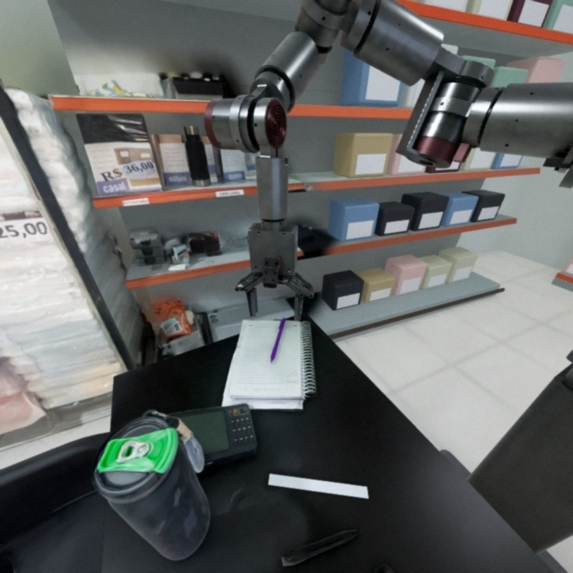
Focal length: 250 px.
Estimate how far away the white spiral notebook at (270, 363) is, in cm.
51.8
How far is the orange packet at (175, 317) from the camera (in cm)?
133.7
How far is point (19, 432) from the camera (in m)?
1.060
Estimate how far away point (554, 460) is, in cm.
47.6
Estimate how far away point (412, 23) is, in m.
0.403
